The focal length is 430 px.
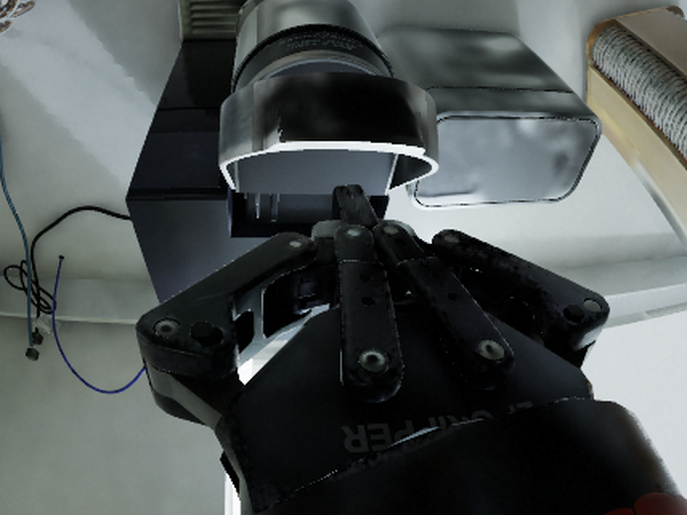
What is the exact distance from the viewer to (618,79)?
51.4 centimetres

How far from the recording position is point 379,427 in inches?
2.87

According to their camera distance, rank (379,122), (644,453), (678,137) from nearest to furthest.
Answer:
(644,453) < (379,122) < (678,137)

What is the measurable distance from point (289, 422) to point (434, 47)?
1.699ft

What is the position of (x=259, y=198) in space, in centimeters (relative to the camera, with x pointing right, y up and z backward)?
(-6.5, 4.6, -32.0)

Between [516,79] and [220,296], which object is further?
[516,79]

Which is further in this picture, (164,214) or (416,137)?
(164,214)

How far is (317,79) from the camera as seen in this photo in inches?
6.58

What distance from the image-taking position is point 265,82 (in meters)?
0.173

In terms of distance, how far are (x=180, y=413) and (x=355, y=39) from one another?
24.0 centimetres

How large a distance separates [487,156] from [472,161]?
17 millimetres

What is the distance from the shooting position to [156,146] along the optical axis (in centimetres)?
32.1

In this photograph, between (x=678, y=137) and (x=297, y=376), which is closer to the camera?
(x=297, y=376)

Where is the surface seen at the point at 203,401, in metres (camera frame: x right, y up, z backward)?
(-0.028, -0.030, -0.081)

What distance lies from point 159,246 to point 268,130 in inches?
8.01

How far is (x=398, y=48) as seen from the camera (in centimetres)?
48.3

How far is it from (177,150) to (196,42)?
229 mm

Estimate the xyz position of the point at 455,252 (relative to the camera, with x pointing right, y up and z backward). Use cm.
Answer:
(3.3, 0.1, -12.5)

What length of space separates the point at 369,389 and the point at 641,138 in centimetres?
64.3

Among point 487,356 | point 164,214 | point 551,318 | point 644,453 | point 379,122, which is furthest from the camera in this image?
point 164,214

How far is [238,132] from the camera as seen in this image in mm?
184

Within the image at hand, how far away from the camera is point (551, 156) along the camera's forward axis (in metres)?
0.451

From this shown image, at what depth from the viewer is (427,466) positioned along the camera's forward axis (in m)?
0.043
